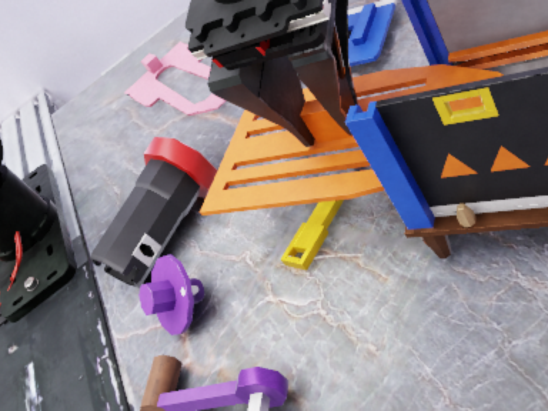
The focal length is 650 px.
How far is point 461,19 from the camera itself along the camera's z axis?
371 mm

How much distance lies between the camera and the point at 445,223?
0.339 m

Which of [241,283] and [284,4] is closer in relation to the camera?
[284,4]

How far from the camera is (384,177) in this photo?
32.1 cm

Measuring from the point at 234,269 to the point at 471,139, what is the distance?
8.17 inches

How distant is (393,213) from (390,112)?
12.6 centimetres

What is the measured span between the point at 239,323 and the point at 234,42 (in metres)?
0.180

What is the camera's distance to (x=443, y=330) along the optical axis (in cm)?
33.9

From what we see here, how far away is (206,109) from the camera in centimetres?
60.6

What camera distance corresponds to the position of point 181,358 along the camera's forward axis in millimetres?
419

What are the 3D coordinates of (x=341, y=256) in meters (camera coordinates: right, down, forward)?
(0.042, 0.032, 0.407)

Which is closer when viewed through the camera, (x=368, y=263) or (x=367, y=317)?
(x=367, y=317)

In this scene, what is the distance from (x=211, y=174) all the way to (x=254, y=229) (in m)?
0.062

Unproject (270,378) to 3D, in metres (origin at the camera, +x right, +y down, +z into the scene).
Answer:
(-0.002, 0.091, 0.344)

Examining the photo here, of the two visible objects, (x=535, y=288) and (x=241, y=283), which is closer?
(x=535, y=288)

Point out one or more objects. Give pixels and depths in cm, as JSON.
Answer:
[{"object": "purple disc", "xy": [167, 298], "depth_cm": 41.9}, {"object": "lever", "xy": [160, 396], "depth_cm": 38.5}, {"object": "grate", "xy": [353, 186], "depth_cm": 36.1}, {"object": "pink flat looped plate", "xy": [150, 86], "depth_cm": 69.8}]

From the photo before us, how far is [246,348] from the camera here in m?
0.397

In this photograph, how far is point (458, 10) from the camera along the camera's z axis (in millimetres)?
367
